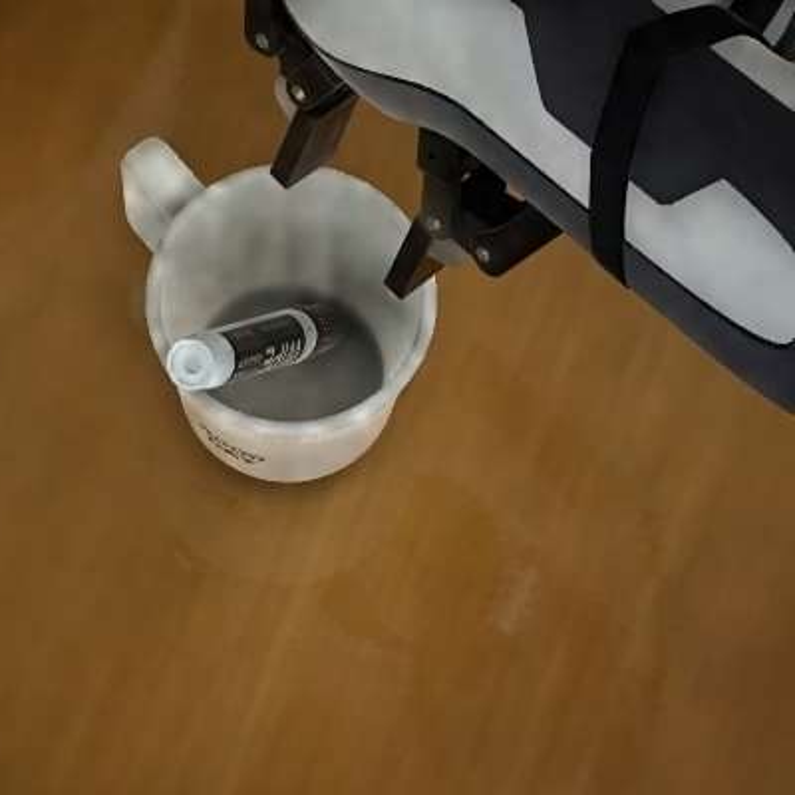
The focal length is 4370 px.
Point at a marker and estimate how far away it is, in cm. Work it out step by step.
Position in the image: (185, 362)
Endpoints: (234, 324), (249, 377)
Size in pixels = √((249 - 234)² + (377 - 324)²) = 55 px
Real size ≈ 1.8 cm
Distance = focal length · real size / size in pixels = 4370 · 1.8 / 55 = 143.0 cm
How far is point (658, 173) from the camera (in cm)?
93.9
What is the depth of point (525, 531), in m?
1.50
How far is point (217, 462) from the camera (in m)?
1.51
